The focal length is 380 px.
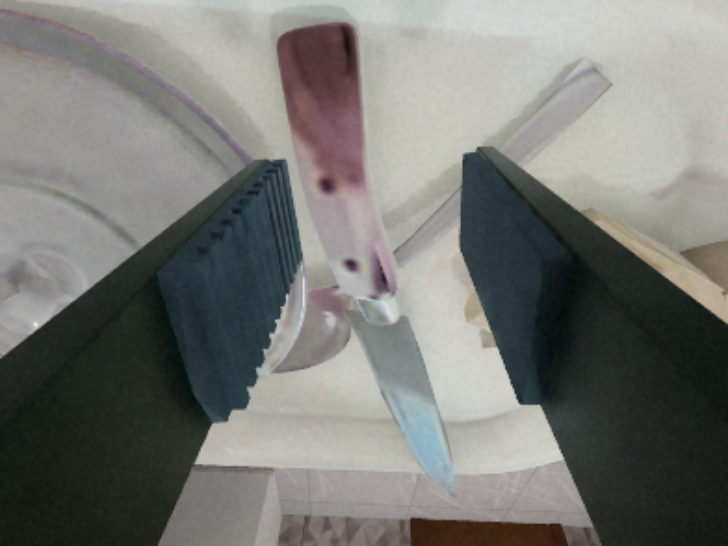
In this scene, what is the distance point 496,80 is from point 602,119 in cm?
3.6

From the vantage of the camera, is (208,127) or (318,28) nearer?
(318,28)

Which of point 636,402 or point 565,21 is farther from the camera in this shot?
point 565,21

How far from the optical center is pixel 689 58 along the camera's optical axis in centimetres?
9.1

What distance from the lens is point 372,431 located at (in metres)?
0.217

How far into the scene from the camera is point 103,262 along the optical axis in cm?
11.7

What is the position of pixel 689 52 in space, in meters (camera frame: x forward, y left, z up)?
(0.089, -0.081, 0.055)

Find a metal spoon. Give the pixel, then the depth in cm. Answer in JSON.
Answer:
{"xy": [533, 140], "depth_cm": 11.2}

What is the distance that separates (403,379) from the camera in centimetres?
16.3

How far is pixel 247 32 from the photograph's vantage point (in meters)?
0.099

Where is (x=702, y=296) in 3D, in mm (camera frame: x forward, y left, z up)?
(119, -107, -7)

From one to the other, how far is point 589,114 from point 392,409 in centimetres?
14.1

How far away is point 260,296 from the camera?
0.065 meters

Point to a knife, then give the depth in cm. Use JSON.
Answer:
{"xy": [325, 160], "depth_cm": 10.3}

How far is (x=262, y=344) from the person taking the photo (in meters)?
0.065

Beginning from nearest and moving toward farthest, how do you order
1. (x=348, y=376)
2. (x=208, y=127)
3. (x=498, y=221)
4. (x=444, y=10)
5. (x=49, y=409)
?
(x=49, y=409) → (x=498, y=221) → (x=444, y=10) → (x=208, y=127) → (x=348, y=376)

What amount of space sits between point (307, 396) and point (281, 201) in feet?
0.507

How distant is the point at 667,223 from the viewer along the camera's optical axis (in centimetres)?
13.3

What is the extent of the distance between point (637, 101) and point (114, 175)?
0.151 metres
